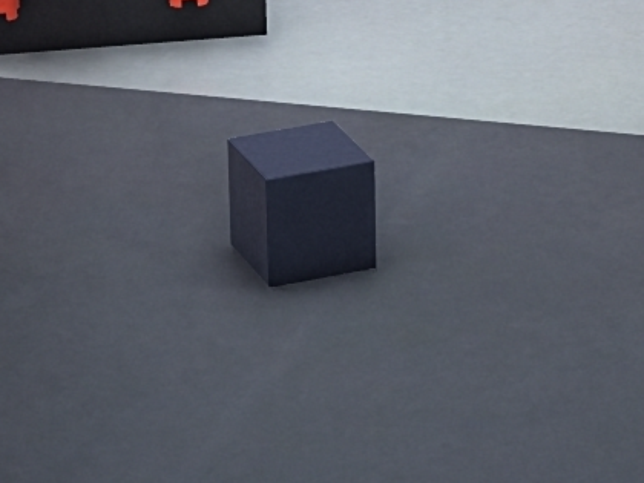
- How far away does the dark cube near (285, 195) sit from the point where this was shot? Tell me briefly.
- The depth is 39.9 inches.
- In this picture, how far from the camera is the spot at pixel (3, 404)? Tell me briefly.
- 38.1 inches from the camera.
- How far do you reckon the spot at pixel (394, 350) is from the dark cube near (285, 195)? Tell me briefly.
- approx 2.1 inches
- What depth would a depth sensor at the camera report for the spot at pixel (630, 353)? Tell me briefly.
- Somewhere near 38.8 inches.
- How far is the spot at pixel (77, 123) located from the spot at pixel (462, 224)? Tell me briefly.
- Around 5.0 inches.
- Find the depth of the spot at pixel (609, 269). Tell me briefly.
- Somewhere near 40.5 inches.
- Guess how far the spot at pixel (77, 123) is from the lens. Tell me briefly.
- 44.2 inches, roughly.
- How far away from the viewer does the spot at pixel (462, 224) sit? Tell me briefly.
- Approximately 41.6 inches.
